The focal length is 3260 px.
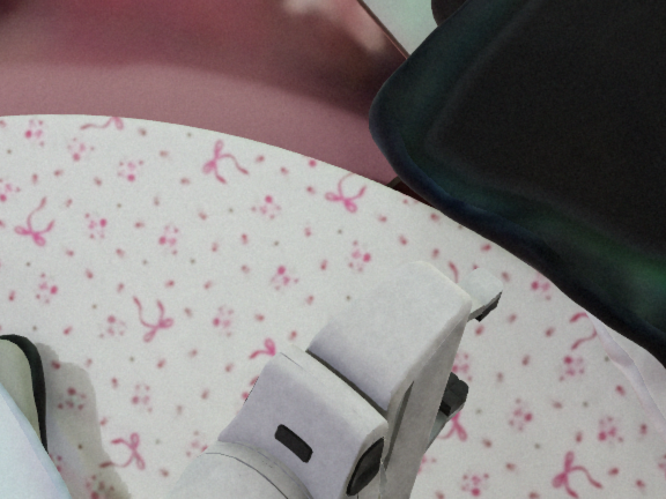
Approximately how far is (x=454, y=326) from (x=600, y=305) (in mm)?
163

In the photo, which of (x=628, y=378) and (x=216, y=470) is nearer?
(x=216, y=470)

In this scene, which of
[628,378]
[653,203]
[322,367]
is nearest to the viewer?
[322,367]

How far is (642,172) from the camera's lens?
5.548ft

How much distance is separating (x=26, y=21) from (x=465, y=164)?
20.01 inches

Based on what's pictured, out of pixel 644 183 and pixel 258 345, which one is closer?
pixel 644 183

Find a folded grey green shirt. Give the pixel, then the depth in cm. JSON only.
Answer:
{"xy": [15, 367], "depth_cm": 193.7}

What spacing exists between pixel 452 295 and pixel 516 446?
41.1cm

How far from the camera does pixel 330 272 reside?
1988 mm

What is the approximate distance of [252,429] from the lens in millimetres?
1547

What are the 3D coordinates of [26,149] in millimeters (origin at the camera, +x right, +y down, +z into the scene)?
(-193, -63, 2043)

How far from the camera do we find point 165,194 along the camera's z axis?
201.9 cm

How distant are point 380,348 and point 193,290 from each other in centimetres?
48.6

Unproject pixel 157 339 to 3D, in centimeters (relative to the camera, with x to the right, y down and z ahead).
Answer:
(-10.8, 5.5, 200.0)

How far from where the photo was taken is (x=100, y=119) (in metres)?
2.04

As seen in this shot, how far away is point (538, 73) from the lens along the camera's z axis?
5.623ft

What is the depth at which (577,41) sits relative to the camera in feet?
5.62

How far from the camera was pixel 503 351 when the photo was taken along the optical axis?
1.96 meters
